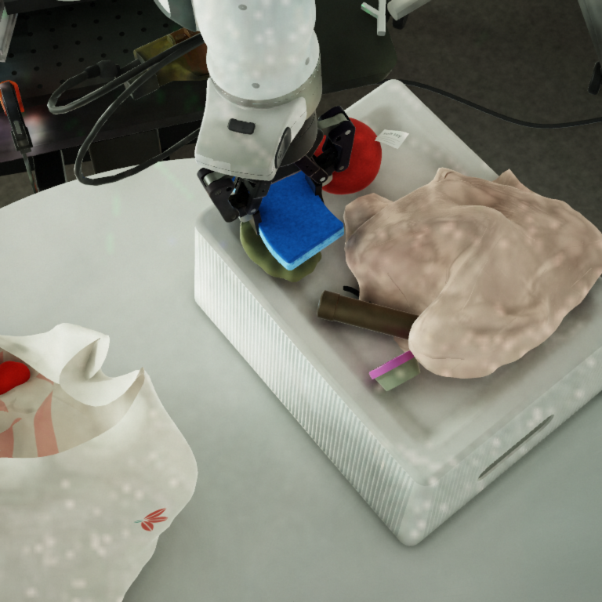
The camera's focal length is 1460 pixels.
- Tell me if the beige cloth near column 512, row 280 is nearer to the camera than 0.5 metres.
- no
- I'd like the distance from the camera to point column 55, row 150. Report lengths in m. Tell me briefly.
- Looks like 1.63 metres.
- Could you check which is nearer to the camera, point column 97, row 2 or point column 184, row 496? Tell me briefly.
- Point column 184, row 496.
- Find out if point column 371, row 96 is farther than 0.9 metres from the camera
- yes
- Estimate the camera's range to point column 350, row 545. Report lengths in m. Tell me briefly.
- Roughly 1.40 metres.
- What's the distance from my viewpoint to point column 36, row 434? Report lengths in m. Answer in a sentence.
- The depth is 1.42 metres.
- For this image, determine the depth of point column 311, row 327. Report lengths in m. Tell me briefly.
- 1.32 metres or so.
